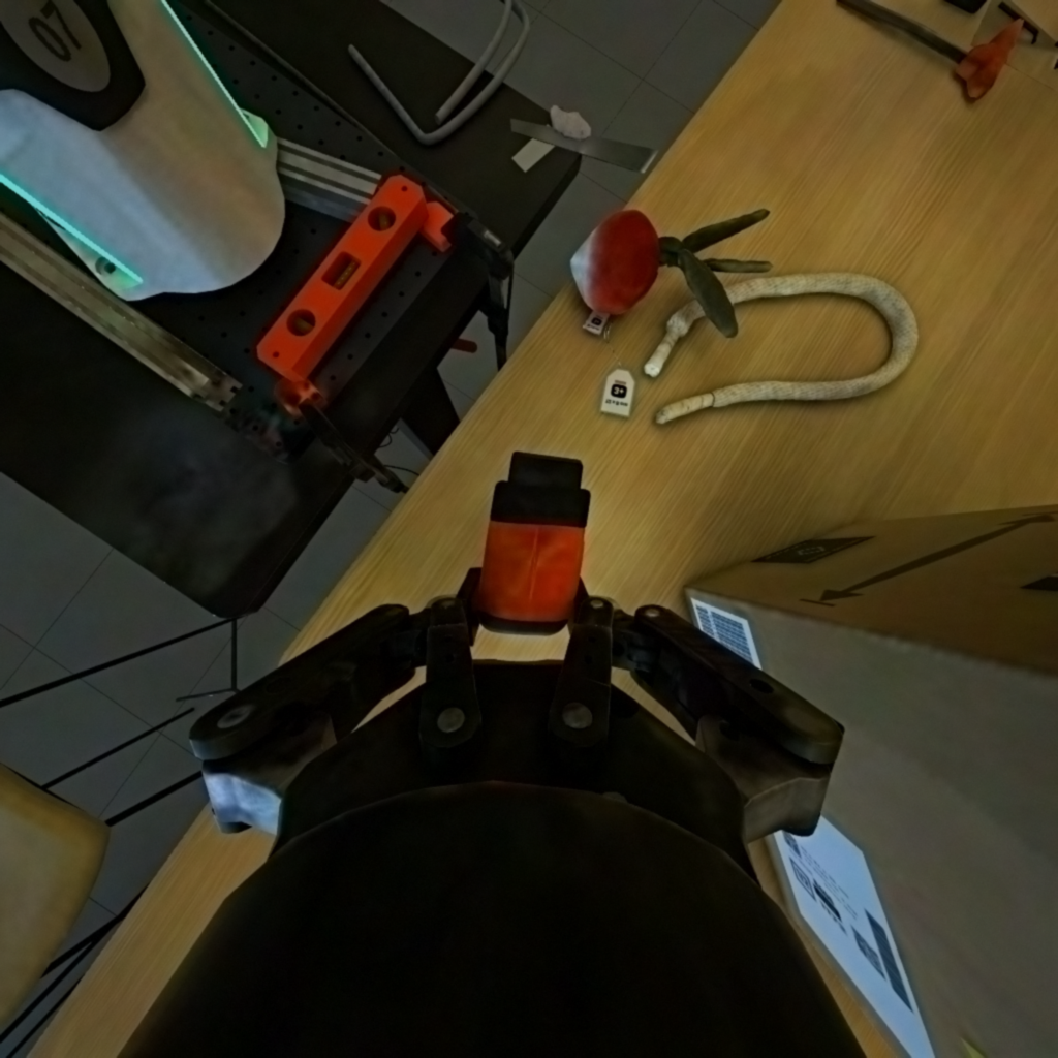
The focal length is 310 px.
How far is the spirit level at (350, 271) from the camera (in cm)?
26.6
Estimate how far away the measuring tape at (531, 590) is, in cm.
12.4
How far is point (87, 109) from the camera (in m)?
0.17
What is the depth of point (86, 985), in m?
0.28
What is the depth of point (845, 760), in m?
0.18
